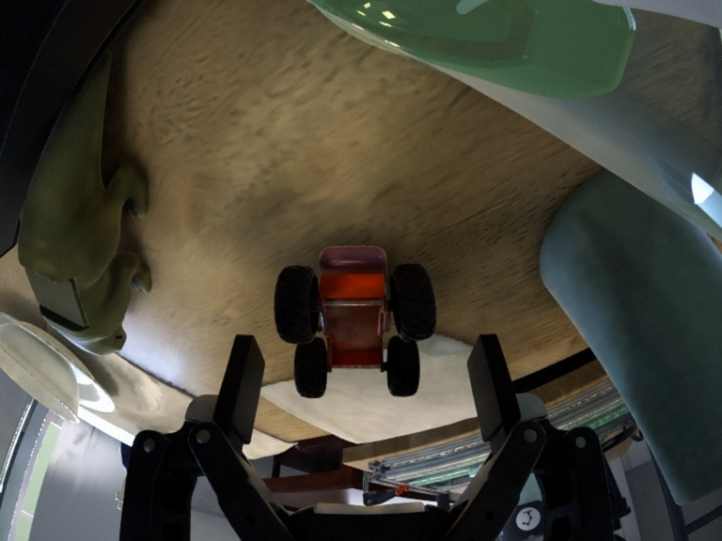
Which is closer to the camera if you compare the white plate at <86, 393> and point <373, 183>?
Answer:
point <373, 183>
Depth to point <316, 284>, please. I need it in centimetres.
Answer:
12.0
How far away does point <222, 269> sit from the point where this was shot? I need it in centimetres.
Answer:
14.8
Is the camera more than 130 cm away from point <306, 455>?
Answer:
yep
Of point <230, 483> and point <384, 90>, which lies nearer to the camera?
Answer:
point <230, 483>
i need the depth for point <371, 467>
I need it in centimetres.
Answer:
49.1
